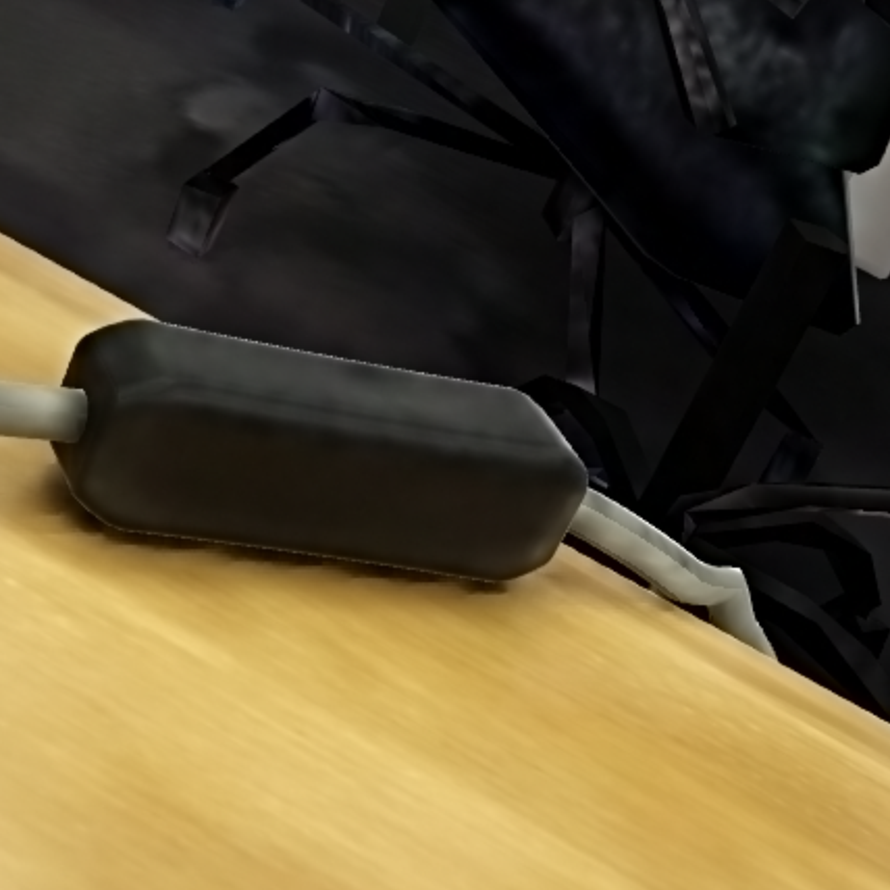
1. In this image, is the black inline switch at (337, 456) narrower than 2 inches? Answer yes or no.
Yes.
